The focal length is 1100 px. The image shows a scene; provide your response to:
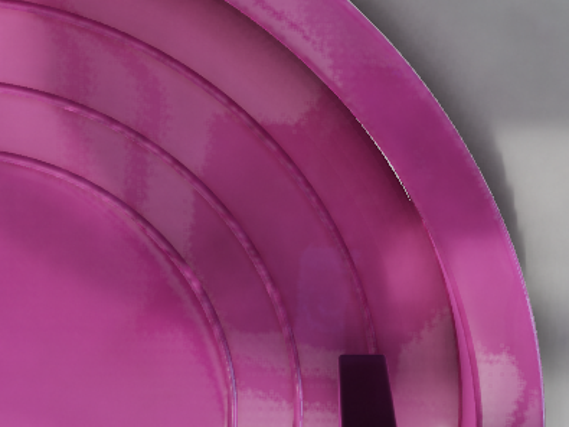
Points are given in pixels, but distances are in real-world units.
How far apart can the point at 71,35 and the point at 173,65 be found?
0.051 feet

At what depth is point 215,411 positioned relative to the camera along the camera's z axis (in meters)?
0.177

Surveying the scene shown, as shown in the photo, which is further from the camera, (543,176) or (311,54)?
(543,176)

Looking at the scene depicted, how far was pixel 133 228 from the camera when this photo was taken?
6.66 inches

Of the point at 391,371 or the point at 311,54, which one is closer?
the point at 311,54

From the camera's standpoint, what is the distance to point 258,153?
16.4 cm

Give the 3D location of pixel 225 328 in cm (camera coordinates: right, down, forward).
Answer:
(-0.9, 1.8, 17.3)

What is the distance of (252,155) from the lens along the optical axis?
0.164m

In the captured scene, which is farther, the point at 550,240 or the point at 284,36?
the point at 550,240

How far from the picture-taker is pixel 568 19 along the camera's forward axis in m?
0.160

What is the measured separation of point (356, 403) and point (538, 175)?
0.047 m

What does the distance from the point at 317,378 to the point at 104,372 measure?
0.034m

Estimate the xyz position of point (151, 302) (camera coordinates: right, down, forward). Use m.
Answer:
(-0.021, 0.014, 0.172)

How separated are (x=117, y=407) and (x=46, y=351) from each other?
0.015 meters

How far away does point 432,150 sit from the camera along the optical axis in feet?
0.483

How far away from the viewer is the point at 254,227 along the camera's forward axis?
16.8cm

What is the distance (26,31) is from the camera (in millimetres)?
161

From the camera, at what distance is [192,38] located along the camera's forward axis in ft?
0.523

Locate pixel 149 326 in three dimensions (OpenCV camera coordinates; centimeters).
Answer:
(-2.1, 1.8, 17.3)

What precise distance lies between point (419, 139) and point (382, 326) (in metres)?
0.036

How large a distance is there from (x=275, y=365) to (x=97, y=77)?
53 mm
